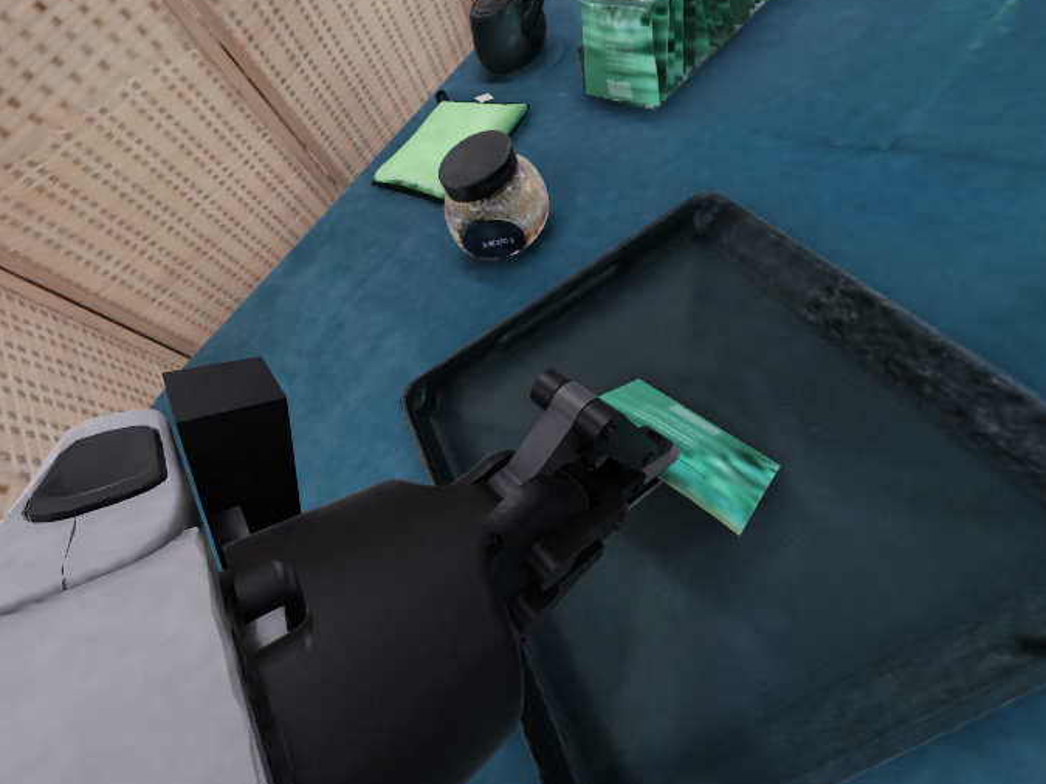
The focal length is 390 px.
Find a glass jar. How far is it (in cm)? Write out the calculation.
Pixel: (501, 214)
Opposite edges: (455, 240), (545, 186)
Size in pixels = sqrt((545 - 455)**2 + (240 - 186)**2) = 105 px
Physical size ~ 8.9 cm
Distance = focal length * physical size / size in pixels = 390 * 8.9 / 105 = 33.1 cm
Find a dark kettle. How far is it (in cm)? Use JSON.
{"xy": [524, 34], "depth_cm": 46.7}
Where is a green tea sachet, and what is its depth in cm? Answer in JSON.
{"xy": [605, 24], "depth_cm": 35.0}
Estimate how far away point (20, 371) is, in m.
0.491
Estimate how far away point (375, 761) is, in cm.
6.7
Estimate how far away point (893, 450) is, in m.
0.207
